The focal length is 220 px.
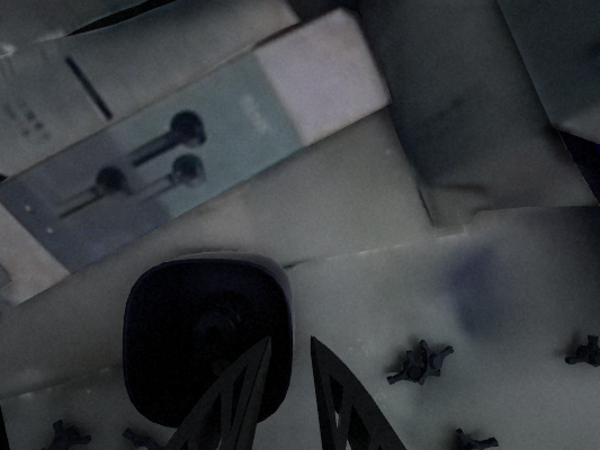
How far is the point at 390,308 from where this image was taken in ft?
0.543

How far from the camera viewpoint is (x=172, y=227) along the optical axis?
16.2 centimetres

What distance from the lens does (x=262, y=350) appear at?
0.089 meters

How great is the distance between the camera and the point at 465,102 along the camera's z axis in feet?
0.417

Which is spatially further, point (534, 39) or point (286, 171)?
point (286, 171)

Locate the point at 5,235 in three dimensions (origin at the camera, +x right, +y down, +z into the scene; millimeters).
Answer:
(-197, 8, 138)

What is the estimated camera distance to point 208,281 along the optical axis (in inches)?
5.79

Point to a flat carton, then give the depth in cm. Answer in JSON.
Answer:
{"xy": [263, 113], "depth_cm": 14.6}

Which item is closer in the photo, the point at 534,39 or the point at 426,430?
the point at 534,39

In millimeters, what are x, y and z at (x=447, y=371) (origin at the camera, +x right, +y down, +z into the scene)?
(111, 112, 166)

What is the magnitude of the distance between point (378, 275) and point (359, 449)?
0.110 metres

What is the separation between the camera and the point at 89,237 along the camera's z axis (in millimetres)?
145

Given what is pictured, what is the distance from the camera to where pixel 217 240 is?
162 millimetres

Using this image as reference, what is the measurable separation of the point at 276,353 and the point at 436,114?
191 mm

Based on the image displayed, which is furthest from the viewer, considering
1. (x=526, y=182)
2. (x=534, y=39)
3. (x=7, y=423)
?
(x=7, y=423)

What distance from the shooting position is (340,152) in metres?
0.167

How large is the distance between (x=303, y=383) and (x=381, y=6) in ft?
0.916
